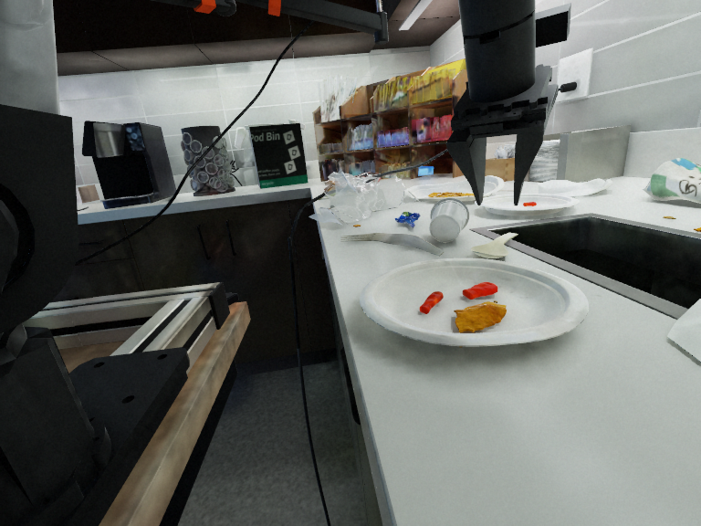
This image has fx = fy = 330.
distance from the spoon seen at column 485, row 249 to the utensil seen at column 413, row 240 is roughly 86 millimetres
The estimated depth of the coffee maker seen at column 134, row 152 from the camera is 1379 millimetres.
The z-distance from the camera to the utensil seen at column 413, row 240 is 412 millimetres.
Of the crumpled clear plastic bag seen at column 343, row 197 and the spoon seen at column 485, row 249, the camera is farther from the crumpled clear plastic bag.
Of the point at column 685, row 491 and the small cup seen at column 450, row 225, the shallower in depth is the point at column 685, row 491.
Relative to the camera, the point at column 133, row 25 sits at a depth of 1353 millimetres.
